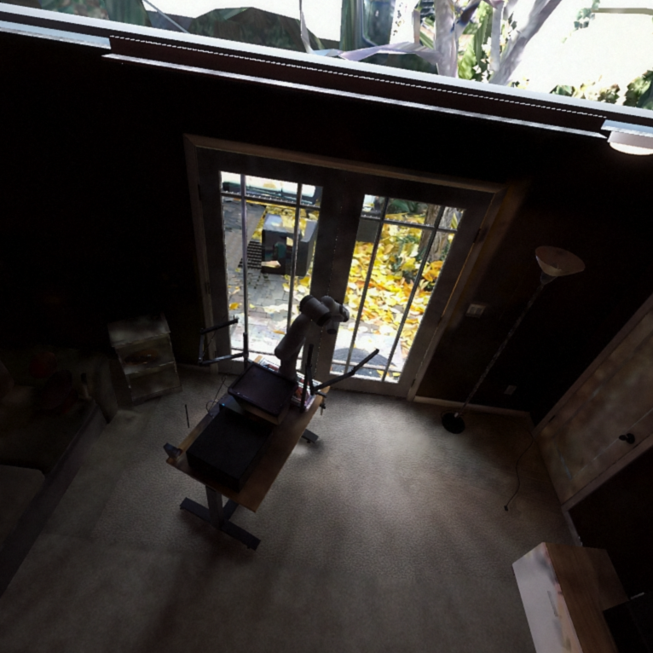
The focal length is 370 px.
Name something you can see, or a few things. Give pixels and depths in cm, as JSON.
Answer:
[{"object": "black rectangular box", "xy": [237, 442], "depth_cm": 209.4}, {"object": "side table", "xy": [148, 379], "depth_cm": 328.0}, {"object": "floor lamp", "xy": [569, 263], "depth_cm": 228.7}, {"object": "dark tapered bin", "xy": [253, 381], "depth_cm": 232.3}]

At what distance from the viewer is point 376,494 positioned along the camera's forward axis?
2.856 meters

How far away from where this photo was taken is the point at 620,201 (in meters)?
2.233

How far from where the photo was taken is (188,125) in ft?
7.013

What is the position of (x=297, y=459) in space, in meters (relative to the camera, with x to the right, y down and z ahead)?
(-0.229, 1.071, 2.981)

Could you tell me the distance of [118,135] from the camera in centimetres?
220.0

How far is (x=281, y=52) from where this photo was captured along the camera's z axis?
7.096ft

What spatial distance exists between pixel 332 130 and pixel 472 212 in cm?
99.7

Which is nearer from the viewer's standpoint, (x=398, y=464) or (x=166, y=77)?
(x=166, y=77)

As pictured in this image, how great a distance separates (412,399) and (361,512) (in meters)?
1.195

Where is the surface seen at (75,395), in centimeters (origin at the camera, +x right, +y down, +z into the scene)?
(-175.7, 48.0, 259.9)

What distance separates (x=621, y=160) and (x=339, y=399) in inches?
103.64

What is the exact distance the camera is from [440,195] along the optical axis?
7.478 ft

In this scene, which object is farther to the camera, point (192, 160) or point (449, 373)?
point (449, 373)

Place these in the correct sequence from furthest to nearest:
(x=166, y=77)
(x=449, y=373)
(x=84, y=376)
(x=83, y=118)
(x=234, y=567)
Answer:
(x=449, y=373)
(x=84, y=376)
(x=234, y=567)
(x=83, y=118)
(x=166, y=77)

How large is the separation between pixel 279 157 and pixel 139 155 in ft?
2.840

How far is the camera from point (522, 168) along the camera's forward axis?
215.2 centimetres

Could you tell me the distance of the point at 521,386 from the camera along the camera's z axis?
10.975 feet
